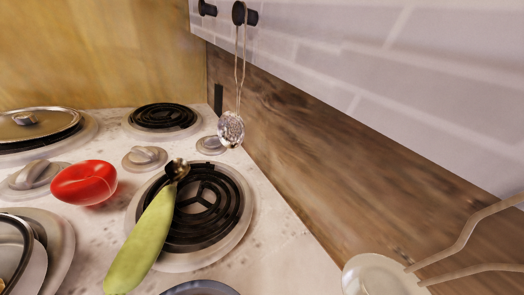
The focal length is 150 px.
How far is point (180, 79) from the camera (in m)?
0.34
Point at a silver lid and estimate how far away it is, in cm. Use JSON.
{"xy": [26, 121], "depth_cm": 19.7}
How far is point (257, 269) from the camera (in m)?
0.14
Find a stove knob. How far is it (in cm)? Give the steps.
Location: (34, 175)
Opposite edges: (29, 162), (40, 186)
Apparent size = √((40 − 29)² + (186 − 162)²) = 26 px
Physical size ≈ 2.9 cm
Depth = focal length × physical size / apparent size = 150 × 2.9 / 26 = 16.7 cm
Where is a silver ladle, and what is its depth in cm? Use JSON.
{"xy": [391, 282], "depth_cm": 8.9}
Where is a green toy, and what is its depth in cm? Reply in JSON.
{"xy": [142, 252], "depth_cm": 11.2}
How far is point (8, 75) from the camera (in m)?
0.22
